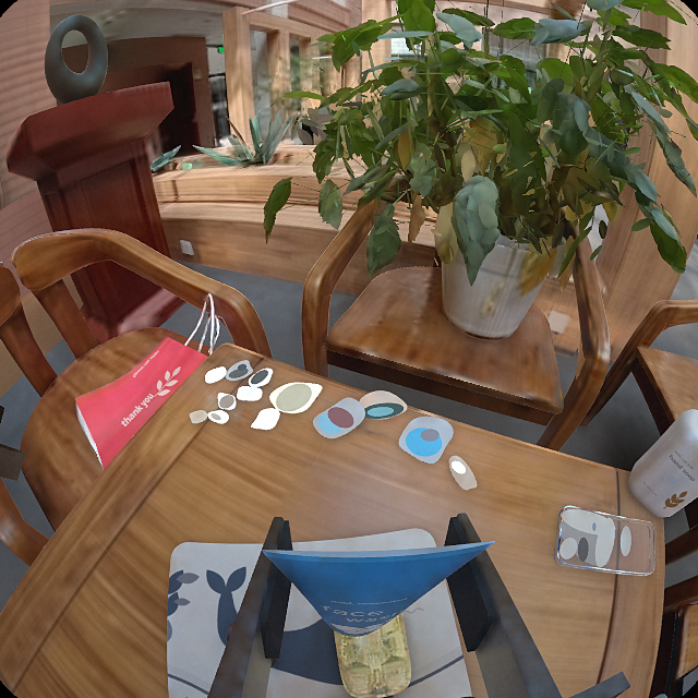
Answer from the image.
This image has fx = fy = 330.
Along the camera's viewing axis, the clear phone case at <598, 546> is 9.4 inches out.
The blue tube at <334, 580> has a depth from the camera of 3.6 inches.
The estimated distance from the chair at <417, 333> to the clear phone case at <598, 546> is 24.7 inches.
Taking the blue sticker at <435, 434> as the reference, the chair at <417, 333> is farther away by 17.0 inches.
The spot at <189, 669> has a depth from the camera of 6.7 inches.
